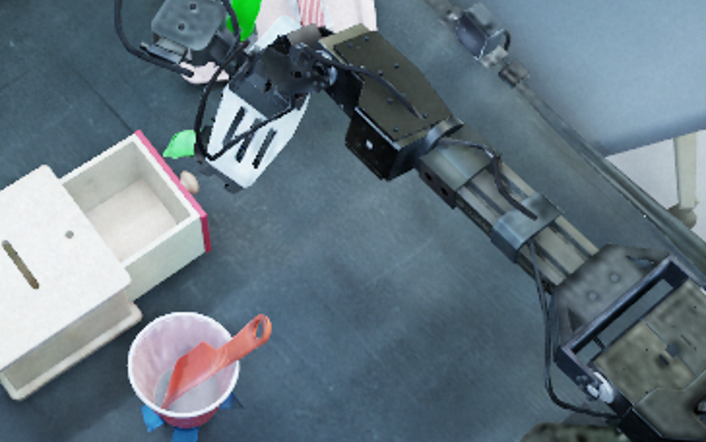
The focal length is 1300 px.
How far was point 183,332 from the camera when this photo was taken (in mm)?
1217

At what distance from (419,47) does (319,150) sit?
17.1cm

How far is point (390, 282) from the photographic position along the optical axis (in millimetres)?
1332

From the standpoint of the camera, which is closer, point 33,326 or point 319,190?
point 33,326

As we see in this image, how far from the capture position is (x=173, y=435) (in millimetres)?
1256

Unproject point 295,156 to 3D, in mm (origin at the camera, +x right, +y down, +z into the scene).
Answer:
(-61, -69, 1384)

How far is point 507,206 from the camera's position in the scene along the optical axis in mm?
870

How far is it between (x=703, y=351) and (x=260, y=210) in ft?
2.087

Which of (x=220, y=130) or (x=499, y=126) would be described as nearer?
(x=220, y=130)

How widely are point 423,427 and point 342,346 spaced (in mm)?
115

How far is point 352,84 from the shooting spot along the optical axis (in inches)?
36.02

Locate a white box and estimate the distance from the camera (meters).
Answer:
[64,285], 1.196 meters

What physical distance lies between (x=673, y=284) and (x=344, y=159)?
58.0cm

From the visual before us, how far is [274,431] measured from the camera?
49.71 inches

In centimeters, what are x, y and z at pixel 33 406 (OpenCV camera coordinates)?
(-31.1, 18.1, 126.1)

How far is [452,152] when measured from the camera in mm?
887

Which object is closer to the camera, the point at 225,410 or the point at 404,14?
the point at 225,410

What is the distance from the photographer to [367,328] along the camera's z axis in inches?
51.58
